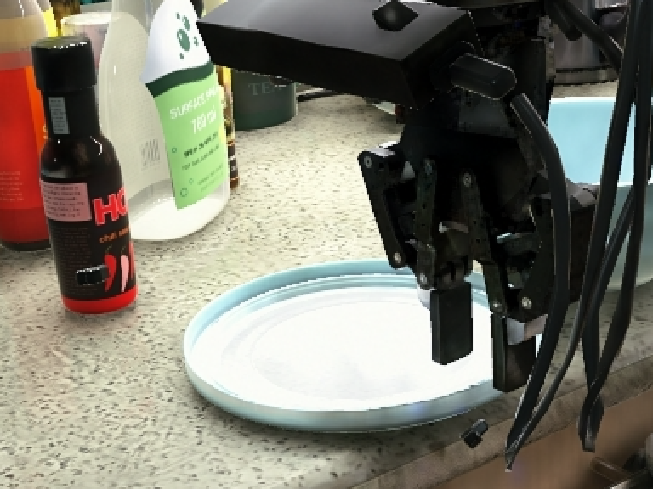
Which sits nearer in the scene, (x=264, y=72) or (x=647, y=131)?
(x=647, y=131)

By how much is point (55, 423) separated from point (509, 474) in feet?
0.786

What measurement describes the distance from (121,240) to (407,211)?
0.205 meters

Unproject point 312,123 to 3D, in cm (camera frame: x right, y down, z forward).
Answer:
(-1.3, -10.7, 113.0)

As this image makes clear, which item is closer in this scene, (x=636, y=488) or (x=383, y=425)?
(x=383, y=425)

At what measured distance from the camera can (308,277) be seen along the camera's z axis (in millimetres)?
755

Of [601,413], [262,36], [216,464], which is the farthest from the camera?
[216,464]

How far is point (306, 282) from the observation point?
746 millimetres

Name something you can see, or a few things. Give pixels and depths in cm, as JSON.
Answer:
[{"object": "small dark sauce bottle", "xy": [82, 172], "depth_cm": 71.9}]

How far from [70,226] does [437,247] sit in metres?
0.243

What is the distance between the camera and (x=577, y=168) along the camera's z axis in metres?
0.824

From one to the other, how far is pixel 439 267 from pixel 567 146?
264 millimetres

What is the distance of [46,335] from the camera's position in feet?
2.401

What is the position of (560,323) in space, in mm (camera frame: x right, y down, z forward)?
(76, 26, 415)

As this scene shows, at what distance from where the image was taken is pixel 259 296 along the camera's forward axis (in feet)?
2.397

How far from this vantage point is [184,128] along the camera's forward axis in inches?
33.33

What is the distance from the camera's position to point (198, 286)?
78.6 centimetres

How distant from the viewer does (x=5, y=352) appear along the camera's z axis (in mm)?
714
